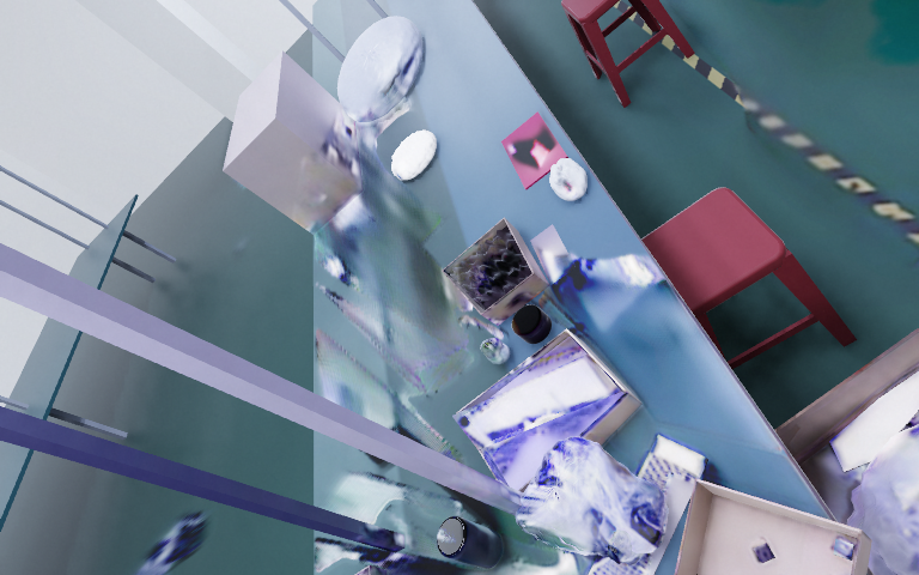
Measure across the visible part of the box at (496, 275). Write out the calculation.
Actual size ≈ 19.3 cm
Opposite edges: (468, 300), (528, 249)
Apparent size = √((528 - 468)² + (300 - 249)²) = 79 px
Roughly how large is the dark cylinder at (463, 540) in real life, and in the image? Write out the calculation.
Actual size ≈ 12.6 cm
Opposite edges: (438, 532), (501, 553)
Apparent size = √((501 - 438)² + (553 - 532)²) = 66 px
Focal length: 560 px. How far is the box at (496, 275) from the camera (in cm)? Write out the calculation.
Depth = focal length · actual size / apparent size = 560 · 19.3 / 79 = 136.8 cm
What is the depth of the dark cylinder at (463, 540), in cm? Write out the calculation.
Depth = focal length · actual size / apparent size = 560 · 12.6 / 66 = 106.9 cm
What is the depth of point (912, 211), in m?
1.506
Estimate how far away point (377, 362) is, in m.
1.565
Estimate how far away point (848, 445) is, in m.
1.003
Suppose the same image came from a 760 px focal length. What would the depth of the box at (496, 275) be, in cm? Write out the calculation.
Depth = focal length · actual size / apparent size = 760 · 19.3 / 79 = 185.7 cm
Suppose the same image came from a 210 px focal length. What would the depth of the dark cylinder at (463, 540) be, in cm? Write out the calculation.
Depth = focal length · actual size / apparent size = 210 · 12.6 / 66 = 40.1 cm
